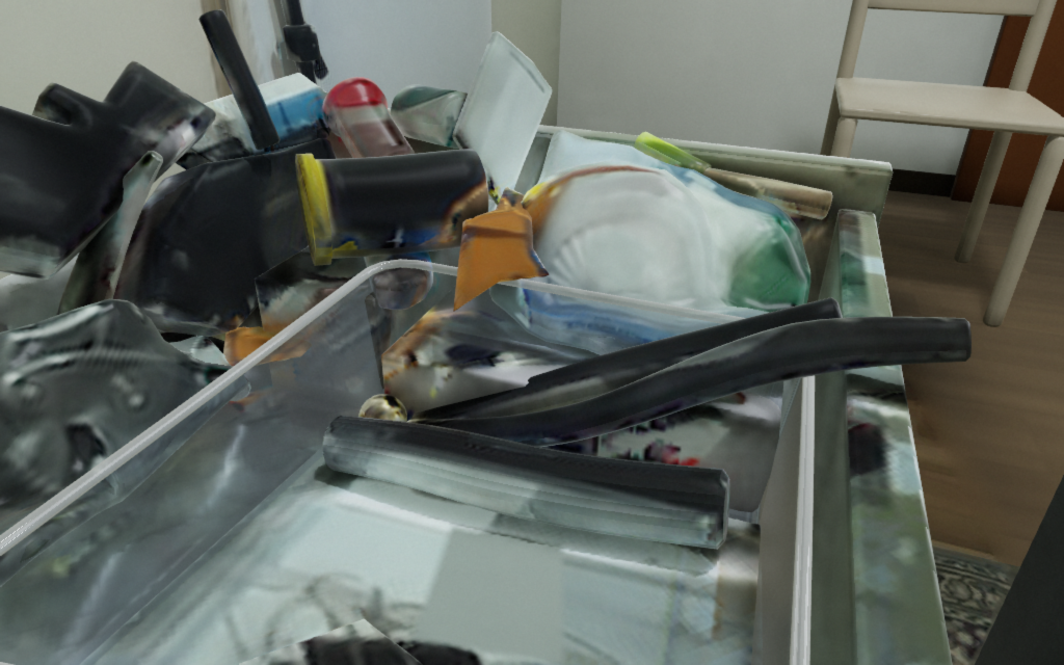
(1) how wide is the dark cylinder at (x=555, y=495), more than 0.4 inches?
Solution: Yes
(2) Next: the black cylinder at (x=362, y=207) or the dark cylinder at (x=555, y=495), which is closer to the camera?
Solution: dark cylinder
